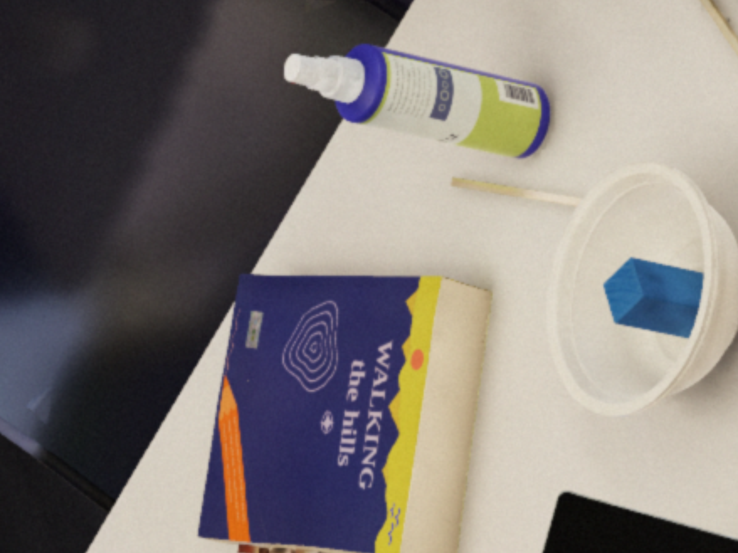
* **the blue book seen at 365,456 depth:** 277 cm
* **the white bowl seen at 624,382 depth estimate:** 259 cm
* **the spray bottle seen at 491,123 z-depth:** 271 cm
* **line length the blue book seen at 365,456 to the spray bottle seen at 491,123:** 24 cm
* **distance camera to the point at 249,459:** 288 cm
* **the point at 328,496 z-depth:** 280 cm
